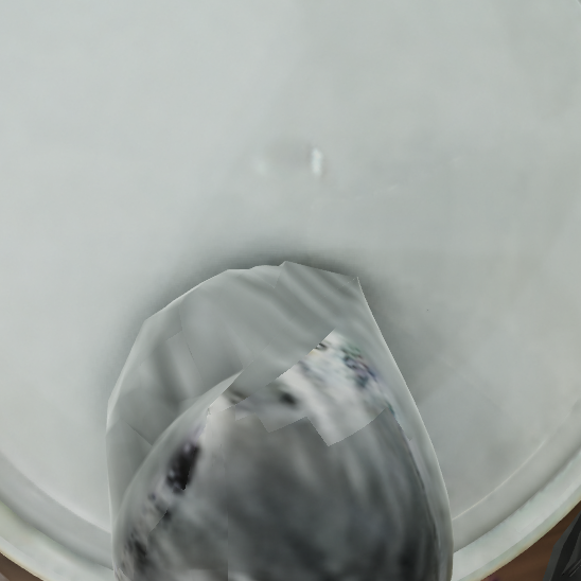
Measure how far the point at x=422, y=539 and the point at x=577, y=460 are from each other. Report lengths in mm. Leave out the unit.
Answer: 126
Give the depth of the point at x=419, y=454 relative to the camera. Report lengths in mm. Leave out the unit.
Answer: 107
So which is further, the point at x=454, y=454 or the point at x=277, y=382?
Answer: point at x=454, y=454
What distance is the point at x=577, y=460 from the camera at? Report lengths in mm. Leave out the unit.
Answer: 187
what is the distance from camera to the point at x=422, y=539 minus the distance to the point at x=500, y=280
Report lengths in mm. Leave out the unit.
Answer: -73
